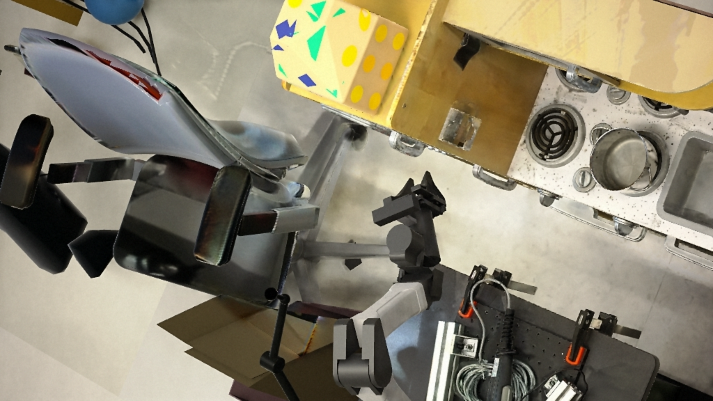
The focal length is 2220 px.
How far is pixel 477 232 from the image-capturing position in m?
5.280

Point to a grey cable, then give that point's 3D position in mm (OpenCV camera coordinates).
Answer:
(463, 370), at (211, 335, 4366)

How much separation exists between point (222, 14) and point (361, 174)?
0.658 meters

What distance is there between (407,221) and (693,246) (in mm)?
766

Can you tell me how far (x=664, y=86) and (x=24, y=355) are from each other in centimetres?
257.1

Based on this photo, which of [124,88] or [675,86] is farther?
[124,88]

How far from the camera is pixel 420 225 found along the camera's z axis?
4244 millimetres

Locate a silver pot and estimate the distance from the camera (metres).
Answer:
(630,157), 4.426 metres

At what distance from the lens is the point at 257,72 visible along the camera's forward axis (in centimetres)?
574.0

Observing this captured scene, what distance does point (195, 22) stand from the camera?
5.888 m

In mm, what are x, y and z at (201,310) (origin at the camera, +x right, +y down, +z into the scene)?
(-347, 247, 4956)

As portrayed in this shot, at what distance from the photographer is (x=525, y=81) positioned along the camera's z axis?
14.912 feet

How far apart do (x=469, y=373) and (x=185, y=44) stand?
1.845 meters

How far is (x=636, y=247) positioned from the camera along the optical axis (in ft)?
16.534

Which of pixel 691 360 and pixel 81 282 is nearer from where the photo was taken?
pixel 691 360

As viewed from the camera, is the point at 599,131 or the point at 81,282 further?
the point at 81,282

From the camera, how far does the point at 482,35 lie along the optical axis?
4.216m

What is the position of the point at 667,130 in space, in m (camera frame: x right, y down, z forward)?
(0.619, -0.139, 4.415)

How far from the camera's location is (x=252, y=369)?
16.049ft
